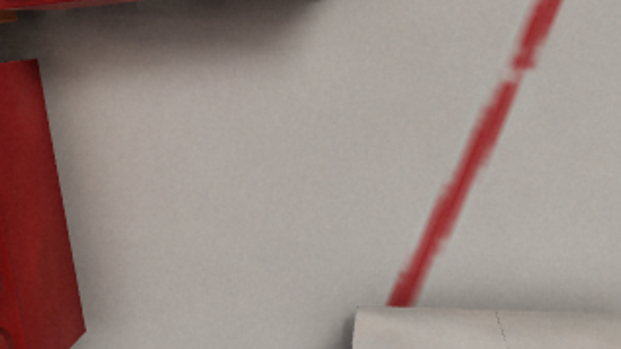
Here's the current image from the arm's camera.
Input: If you measured straight from point (422,342) to point (447,214) with a ruler, what would you get (inches)? Tell me briefly.
Output: Best guess: 0.7 inches.
Input: Kindly provide the distance between point (475,214) and point (130,206). [inches] Answer in a sentence.
Output: The distance is about 1.6 inches.
Input: dist point (153,153) to point (437,300) (inches)? Tell me briefly.
Output: Around 1.4 inches.
